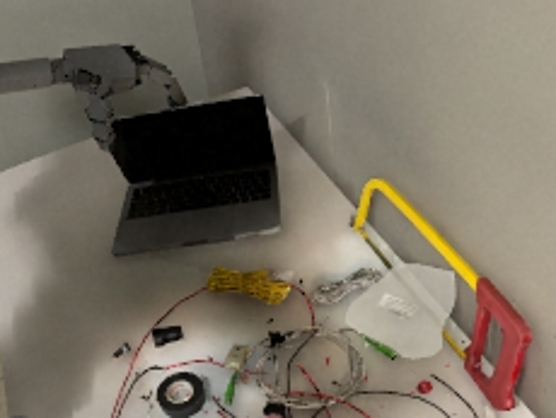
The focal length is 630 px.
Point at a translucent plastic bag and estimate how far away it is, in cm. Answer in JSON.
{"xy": [417, 329], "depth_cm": 88.9}
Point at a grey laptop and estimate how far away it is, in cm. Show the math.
Position in the image: (187, 160)
Edge pixels: (128, 186), (275, 162)
Apparent span = √((275 - 128)² + (186 - 162)²) = 149 px
True span ≈ 30.0 cm
Depth = focal length × true span / apparent span = 630 × 30.0 / 149 = 126.8 cm
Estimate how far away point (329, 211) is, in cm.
111.6
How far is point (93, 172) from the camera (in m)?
1.266
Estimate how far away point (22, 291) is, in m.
1.011
